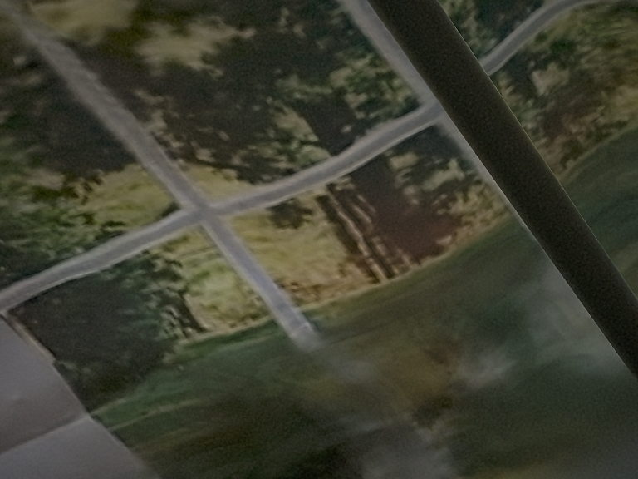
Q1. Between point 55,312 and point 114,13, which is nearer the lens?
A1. Comparing how far point 114,13 and point 55,312 are from the camera, the nearer is point 114,13.

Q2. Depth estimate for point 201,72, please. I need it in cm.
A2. The distance between the lens and point 201,72 is 91.6 centimetres.

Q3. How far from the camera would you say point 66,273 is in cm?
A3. Judging by eye, point 66,273 is 101.9 centimetres from the camera.

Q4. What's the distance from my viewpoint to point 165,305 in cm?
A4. The camera sees point 165,305 at a depth of 103.3 centimetres.

